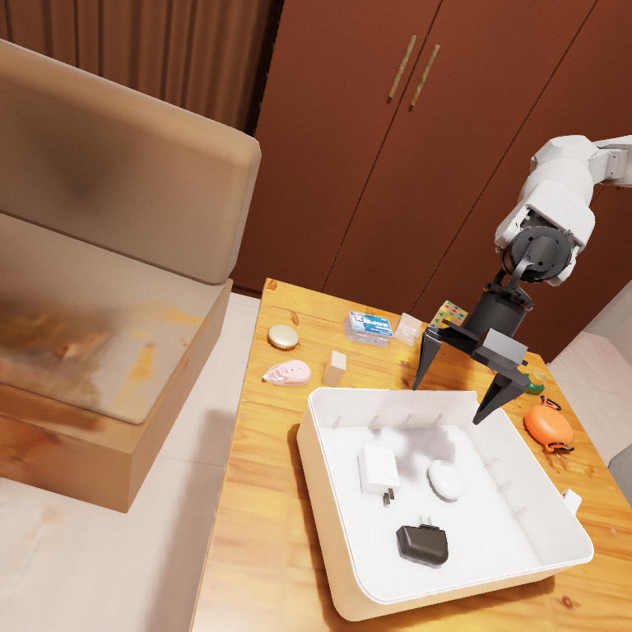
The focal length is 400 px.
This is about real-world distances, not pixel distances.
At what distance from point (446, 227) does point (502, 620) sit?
1448mm

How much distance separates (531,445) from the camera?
0.718 metres

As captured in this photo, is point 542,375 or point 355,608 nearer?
point 355,608

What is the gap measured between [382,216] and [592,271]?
102.0 centimetres

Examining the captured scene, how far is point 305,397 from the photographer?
0.635m

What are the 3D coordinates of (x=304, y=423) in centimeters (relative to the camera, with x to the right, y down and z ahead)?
(-1.5, 14.1, 53.1)

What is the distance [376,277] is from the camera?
1.833m

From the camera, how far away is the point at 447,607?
1.521 feet

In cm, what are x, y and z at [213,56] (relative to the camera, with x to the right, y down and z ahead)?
(-43.6, -110.5, 172.3)

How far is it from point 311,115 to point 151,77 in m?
0.843

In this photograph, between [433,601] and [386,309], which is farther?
[386,309]

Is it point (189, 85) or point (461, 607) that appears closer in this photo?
point (461, 607)

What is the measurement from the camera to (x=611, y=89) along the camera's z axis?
4.509 ft

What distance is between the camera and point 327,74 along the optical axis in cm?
132.9

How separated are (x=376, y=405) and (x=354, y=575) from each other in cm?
24.7

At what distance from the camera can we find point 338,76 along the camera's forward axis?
1.332 meters

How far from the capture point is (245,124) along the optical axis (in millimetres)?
1847
